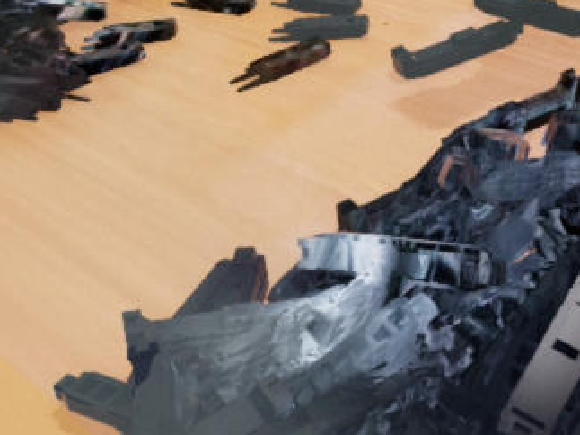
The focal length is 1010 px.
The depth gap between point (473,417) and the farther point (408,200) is nine centimetres.
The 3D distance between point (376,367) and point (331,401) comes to two centimetres.
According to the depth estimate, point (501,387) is thirty-two centimetres from the camera.
